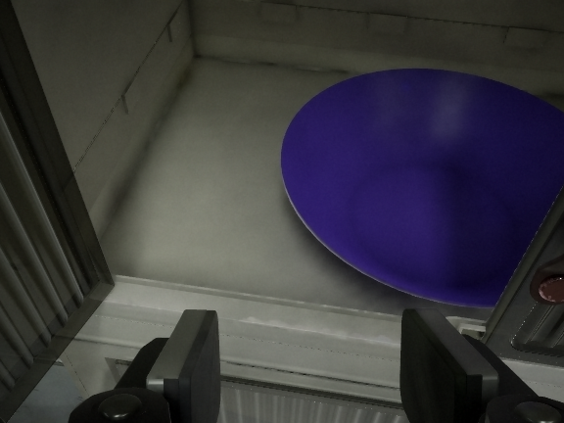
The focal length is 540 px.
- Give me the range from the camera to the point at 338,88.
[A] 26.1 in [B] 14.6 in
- B
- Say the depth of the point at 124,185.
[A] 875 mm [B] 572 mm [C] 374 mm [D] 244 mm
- C
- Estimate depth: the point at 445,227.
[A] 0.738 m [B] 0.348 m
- B
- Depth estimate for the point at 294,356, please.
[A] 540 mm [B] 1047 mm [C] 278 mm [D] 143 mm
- C
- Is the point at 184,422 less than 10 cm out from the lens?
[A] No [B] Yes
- B
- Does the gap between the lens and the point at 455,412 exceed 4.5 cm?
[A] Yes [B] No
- A
